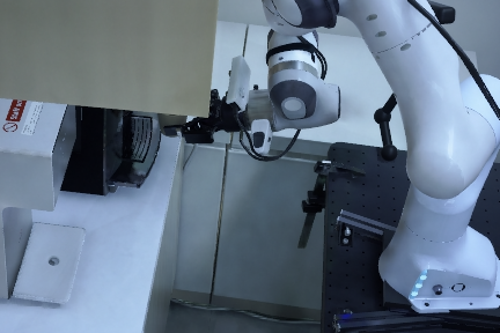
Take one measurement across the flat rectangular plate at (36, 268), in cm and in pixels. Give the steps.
Physical span ≈ 9.7 cm
Edge pixels: (26, 255), (76, 267)
Span in pixels = √((76 − 26)² + (267 − 255)²) = 51 px
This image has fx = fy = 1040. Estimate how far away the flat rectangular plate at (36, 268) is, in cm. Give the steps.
Depth = focal length × physical span / span in pixels = 1040 × 9.7 / 51 = 197.8 cm
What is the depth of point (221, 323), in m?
2.945
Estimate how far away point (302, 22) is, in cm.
157.1
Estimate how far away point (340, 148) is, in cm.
213.1
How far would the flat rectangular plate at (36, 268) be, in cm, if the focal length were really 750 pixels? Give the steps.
Depth = focal length × physical span / span in pixels = 750 × 9.7 / 51 = 142.6 cm
